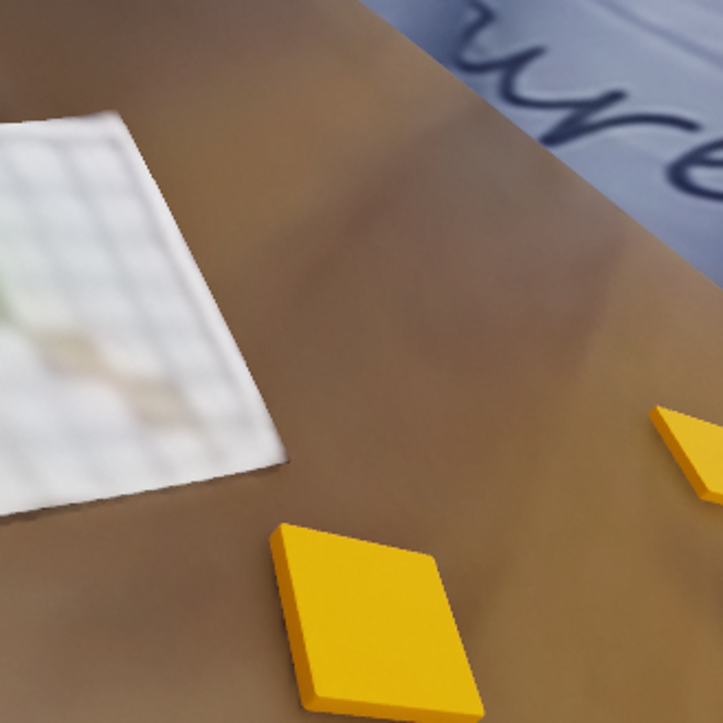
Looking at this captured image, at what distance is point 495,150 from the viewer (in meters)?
0.33

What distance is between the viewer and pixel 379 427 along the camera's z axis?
0.592 feet

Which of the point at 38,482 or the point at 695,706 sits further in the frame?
the point at 695,706

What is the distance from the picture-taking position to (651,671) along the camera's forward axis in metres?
0.17

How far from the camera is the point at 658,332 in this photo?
0.29 m

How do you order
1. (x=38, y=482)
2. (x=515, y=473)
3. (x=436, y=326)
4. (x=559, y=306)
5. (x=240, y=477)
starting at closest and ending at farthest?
(x=38, y=482) < (x=240, y=477) < (x=515, y=473) < (x=436, y=326) < (x=559, y=306)

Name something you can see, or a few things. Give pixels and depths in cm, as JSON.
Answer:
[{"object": "orange square tile", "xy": [392, 651], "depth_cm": 13.8}]

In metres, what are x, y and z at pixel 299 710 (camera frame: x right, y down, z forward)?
(-0.007, 0.041, 0.127)

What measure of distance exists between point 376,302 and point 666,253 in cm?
17.7

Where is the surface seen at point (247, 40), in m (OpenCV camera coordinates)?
(-0.029, -0.082, 0.277)

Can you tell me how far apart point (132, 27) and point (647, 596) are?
0.534 feet

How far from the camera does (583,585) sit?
18.0cm

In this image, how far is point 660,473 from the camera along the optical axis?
0.23 m

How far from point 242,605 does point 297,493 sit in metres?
0.03

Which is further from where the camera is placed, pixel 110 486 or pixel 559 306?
pixel 559 306

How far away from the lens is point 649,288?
1.043 feet

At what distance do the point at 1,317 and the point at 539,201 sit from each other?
20.3cm

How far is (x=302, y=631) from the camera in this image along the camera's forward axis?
132mm
